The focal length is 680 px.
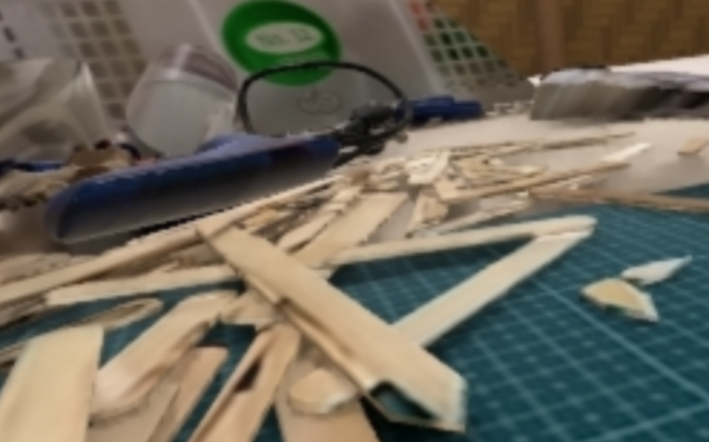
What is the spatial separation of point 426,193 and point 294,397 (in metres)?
0.160

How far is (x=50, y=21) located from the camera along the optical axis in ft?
1.776

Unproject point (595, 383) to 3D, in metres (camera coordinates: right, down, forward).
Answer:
(0.035, 0.024, 0.096)

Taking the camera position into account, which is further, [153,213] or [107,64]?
[107,64]

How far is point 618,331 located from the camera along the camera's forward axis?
110 millimetres

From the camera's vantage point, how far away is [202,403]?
0.114 metres

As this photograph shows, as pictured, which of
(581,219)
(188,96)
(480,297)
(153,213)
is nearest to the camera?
(480,297)

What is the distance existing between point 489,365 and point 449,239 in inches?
2.37

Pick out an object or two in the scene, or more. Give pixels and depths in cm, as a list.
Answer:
- brown stick [630, 202]: 18.6 cm
- pointed stick [363, 345]: 10.9 cm

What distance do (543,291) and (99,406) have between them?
3.11 inches

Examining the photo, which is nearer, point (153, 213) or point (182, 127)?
point (153, 213)

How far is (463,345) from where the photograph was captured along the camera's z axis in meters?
0.116

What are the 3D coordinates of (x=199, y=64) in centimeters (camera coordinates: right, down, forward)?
(-9.9, -10.5, 47.7)

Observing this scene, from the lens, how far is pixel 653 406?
0.087 m

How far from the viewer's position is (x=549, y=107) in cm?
42.7

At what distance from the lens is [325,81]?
1.879 ft

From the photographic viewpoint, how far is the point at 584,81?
395 mm

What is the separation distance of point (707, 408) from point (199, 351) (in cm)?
8.5
